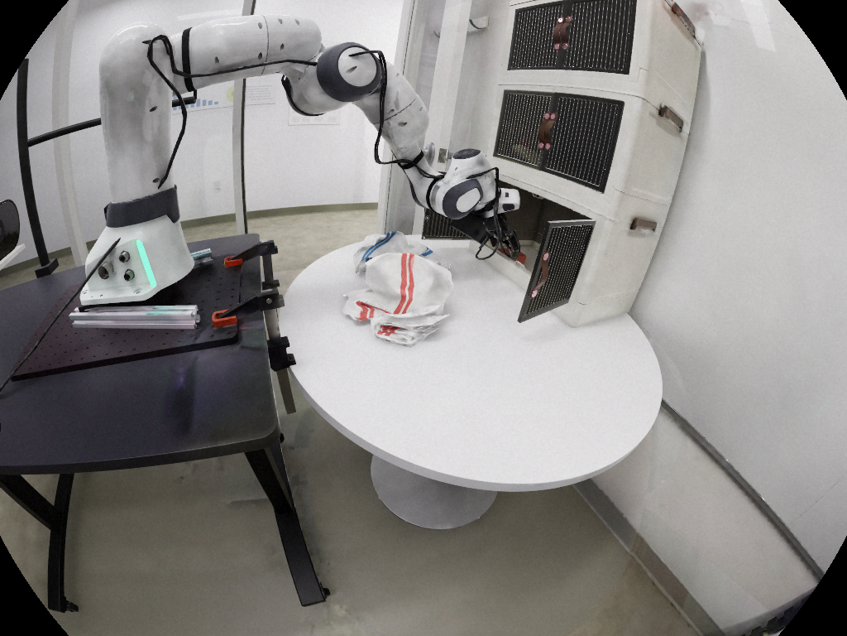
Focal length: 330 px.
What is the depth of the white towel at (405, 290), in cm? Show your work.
Physical span ≈ 16.9 cm
Edge pixels: (375, 336), (427, 259)
Apparent span = sqrt((427 - 375)^2 + (336 - 259)^2) = 93 px
Distance from the camera = focal length * physical span / apparent span = 330 * 16.9 / 93 = 60.0 cm
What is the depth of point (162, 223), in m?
0.361
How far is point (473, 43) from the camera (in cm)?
118.4
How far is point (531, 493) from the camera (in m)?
1.099
